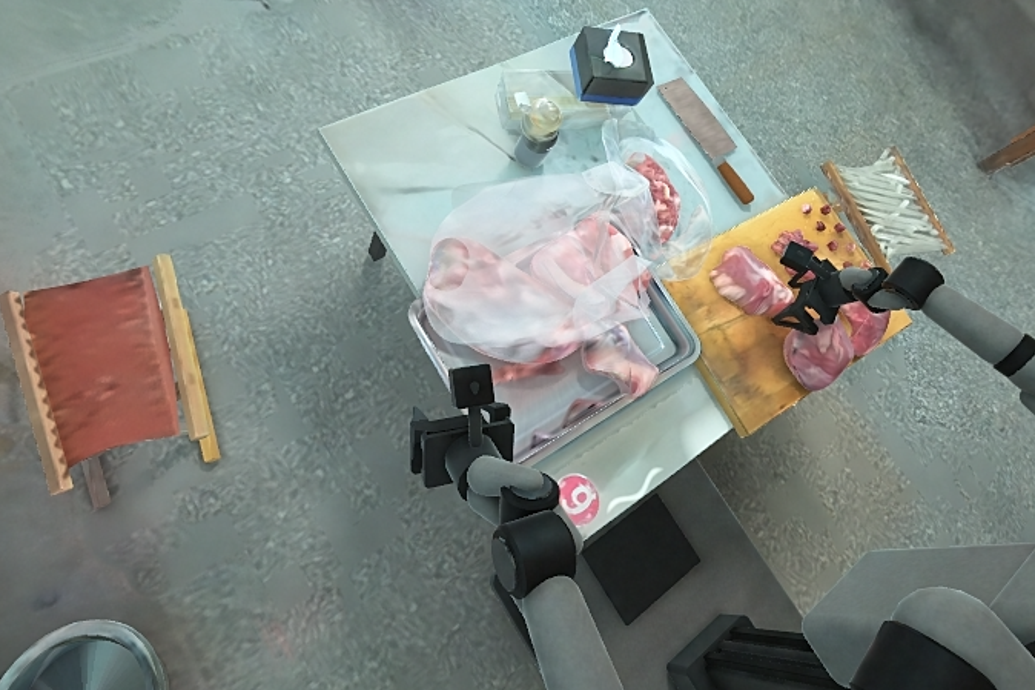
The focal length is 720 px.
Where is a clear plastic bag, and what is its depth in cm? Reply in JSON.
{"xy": [522, 281], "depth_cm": 109.8}
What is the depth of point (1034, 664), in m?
0.530
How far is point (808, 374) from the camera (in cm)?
124.5
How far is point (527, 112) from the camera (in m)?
1.212
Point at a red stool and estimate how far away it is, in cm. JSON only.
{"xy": [102, 391], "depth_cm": 112.9}
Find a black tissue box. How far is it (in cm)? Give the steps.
Location: (585, 48)
Edges: (571, 62), (650, 70)
Apparent size = √((650 - 571)² + (70 - 62)²) = 79 px
Real size ≈ 14.5 cm
Distance from the camera = focal length × real size / apparent size = 720 × 14.5 / 79 = 132.2 cm
